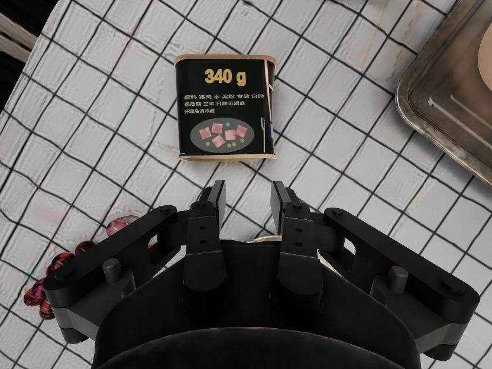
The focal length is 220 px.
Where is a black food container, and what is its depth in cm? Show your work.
Pixel: (214, 104)
Opposite edges: (225, 54), (225, 162)
Size in the image = 162 - 54 = 108 px
Actual size ~ 9.9 cm
Depth = focal length * actual size / size in the image = 220 * 9.9 / 108 = 20.2 cm
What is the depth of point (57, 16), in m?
0.24
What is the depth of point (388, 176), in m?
0.23
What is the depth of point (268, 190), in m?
0.23
